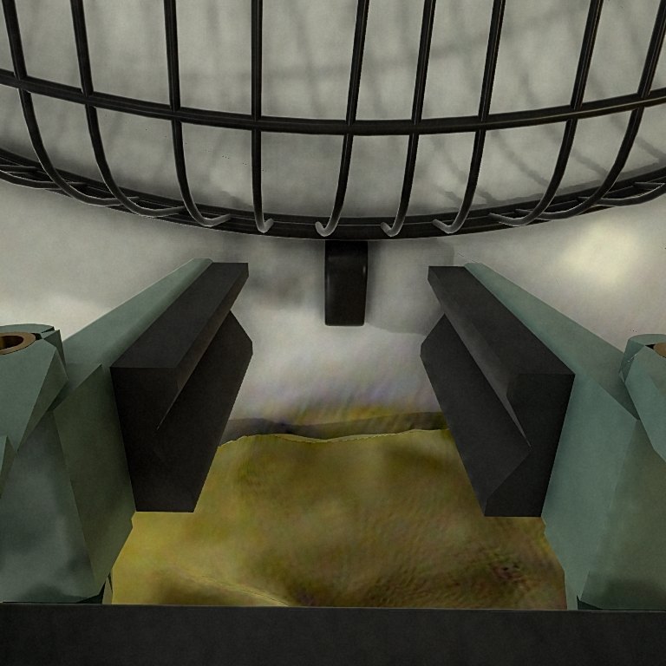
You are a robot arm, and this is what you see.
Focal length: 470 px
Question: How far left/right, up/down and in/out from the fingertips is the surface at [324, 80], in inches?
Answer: Should be 0.1 inches to the left, 1.8 inches up and 0.3 inches forward.

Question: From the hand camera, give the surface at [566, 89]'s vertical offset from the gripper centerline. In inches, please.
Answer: You need 1.7 inches up.

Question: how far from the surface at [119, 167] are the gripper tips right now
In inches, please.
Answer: 2.2 inches in a straight line.

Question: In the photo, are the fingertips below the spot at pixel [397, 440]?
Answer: No.

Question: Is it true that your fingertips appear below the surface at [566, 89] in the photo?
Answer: Yes.

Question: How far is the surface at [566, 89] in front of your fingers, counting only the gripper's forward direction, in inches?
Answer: About 0.3 inches, forward only.

